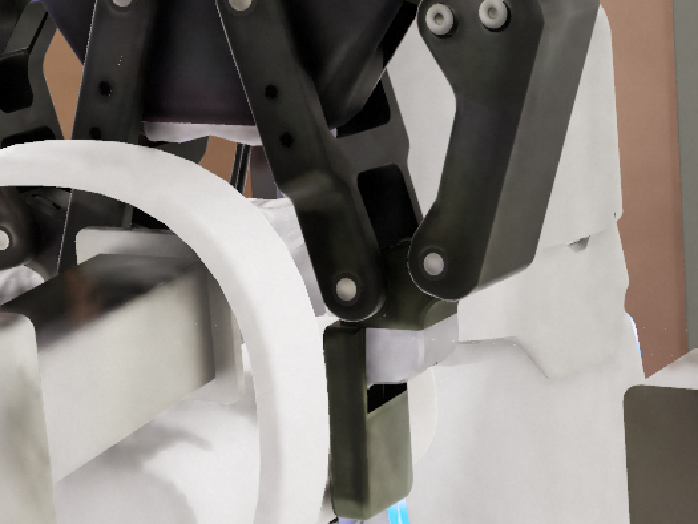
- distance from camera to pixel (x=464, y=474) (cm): 106.7
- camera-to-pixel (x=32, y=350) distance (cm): 40.4
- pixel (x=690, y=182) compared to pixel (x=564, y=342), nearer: pixel (x=564, y=342)
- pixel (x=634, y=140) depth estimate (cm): 220.1
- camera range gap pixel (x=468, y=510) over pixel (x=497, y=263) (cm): 57.8
